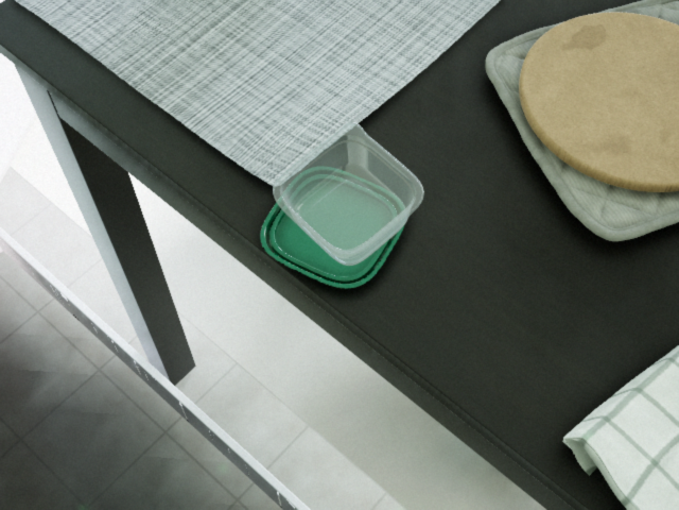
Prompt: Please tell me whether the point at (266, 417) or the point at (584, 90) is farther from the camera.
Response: The point at (266, 417)

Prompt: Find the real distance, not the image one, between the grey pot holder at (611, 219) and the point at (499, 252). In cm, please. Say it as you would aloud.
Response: Eight centimetres

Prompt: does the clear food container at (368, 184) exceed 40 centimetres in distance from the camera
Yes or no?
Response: Yes

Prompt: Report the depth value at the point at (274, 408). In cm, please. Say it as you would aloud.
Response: One hundred thirty-seven centimetres

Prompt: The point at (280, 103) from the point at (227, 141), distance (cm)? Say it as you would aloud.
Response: Six centimetres

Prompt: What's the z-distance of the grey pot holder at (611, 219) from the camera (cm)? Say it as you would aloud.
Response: Sixty-four centimetres

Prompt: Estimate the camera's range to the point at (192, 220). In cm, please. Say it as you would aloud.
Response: Seventy-seven centimetres

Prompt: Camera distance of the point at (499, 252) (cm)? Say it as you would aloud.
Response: Sixty-five centimetres

